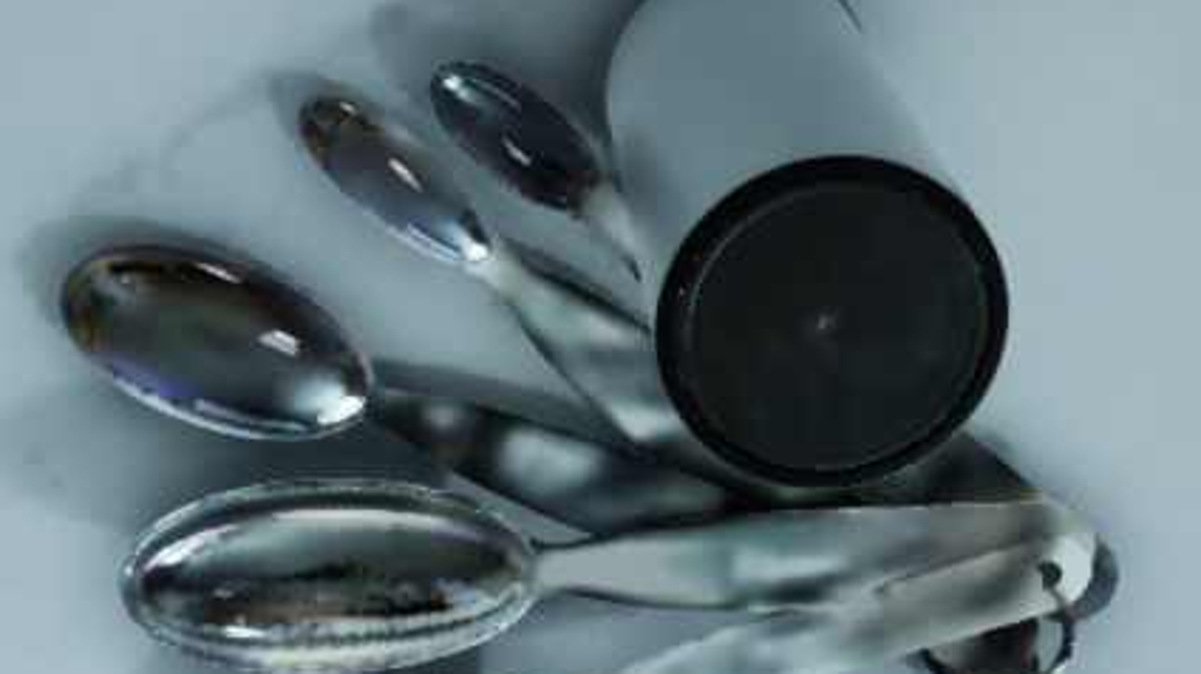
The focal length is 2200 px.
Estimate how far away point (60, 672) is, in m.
0.30
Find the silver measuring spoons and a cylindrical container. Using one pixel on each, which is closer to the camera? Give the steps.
Silver measuring spoons: pixel (205, 327), depth ≈ 27.1 cm
Cylindrical container: pixel (885, 290), depth ≈ 19.6 cm
Comparison: 19.6 < 27.1
Answer: cylindrical container
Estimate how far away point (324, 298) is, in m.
0.28
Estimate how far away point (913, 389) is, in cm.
20.0
